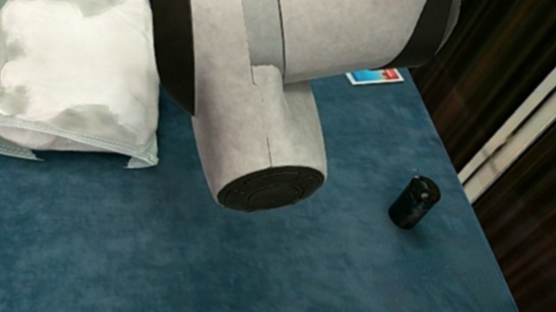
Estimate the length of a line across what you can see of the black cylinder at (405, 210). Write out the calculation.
True size ≈ 3.4 cm
Edges: (394, 201), (418, 221)
Apparent size = √((418 − 394)² + (221 − 201)²) = 31 px
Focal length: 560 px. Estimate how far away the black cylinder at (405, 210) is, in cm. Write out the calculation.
Depth = focal length × true size / apparent size = 560 × 3.4 / 31 = 61.4 cm
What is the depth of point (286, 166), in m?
0.330
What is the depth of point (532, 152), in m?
0.832
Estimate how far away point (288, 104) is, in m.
0.347
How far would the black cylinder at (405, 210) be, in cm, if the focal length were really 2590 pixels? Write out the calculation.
Depth = focal length × true size / apparent size = 2590 × 3.4 / 31 = 284.1 cm
